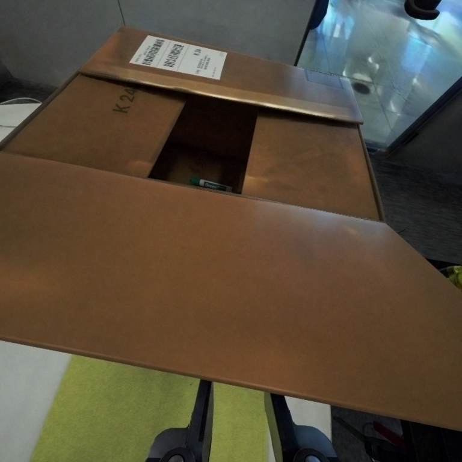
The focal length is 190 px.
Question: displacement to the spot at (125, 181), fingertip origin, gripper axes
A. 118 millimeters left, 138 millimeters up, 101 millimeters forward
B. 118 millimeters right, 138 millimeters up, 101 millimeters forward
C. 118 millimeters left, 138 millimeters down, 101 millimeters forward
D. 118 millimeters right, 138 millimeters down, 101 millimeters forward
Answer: A. 118 millimeters left, 138 millimeters up, 101 millimeters forward

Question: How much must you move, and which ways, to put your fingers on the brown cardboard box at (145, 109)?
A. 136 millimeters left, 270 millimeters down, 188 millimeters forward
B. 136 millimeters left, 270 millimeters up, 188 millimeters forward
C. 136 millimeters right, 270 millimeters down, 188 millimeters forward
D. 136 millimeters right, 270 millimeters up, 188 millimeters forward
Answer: B. 136 millimeters left, 270 millimeters up, 188 millimeters forward

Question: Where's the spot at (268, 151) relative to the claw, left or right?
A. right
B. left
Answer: A. right

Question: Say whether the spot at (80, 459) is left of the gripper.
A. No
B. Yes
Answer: B. Yes

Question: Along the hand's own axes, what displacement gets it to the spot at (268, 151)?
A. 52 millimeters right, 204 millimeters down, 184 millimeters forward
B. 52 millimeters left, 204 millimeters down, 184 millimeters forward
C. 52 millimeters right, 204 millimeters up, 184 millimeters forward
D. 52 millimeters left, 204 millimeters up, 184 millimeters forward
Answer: C. 52 millimeters right, 204 millimeters up, 184 millimeters forward

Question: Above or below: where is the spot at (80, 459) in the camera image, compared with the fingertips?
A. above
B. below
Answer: B. below

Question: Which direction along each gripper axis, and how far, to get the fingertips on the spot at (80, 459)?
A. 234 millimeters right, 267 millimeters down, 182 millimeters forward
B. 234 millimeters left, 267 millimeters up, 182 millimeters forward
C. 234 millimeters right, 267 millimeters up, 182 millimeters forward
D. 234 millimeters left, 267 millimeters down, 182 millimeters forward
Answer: D. 234 millimeters left, 267 millimeters down, 182 millimeters forward

